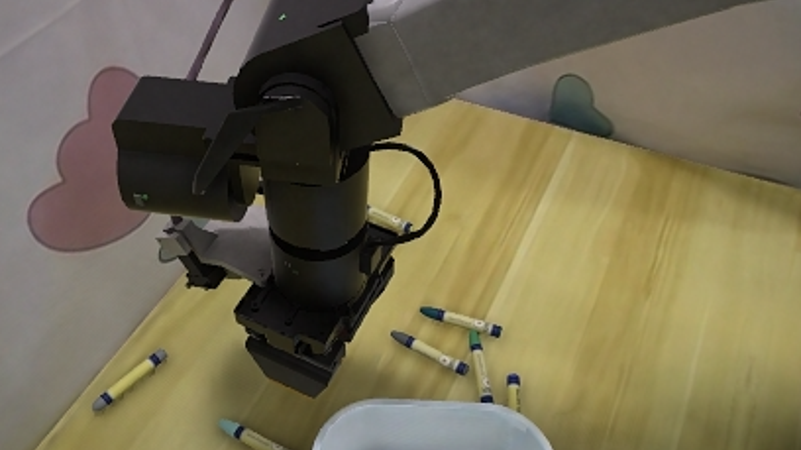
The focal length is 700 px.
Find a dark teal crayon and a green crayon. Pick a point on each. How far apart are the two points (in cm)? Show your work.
Dark teal crayon: at (428, 311), depth ≈ 60.7 cm
Green crayon: at (483, 388), depth ≈ 55.3 cm
Offset in the image plane ≈ 6.7 cm
Depth offset = 60.7 - 55.3 = 5.4 cm
Total distance = √(offset in the image plane² + depth offset²) = √(6.7² + 5.4²) = 8.6 cm
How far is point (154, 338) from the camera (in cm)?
61.5
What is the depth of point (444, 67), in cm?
27.6
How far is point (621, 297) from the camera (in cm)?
61.7
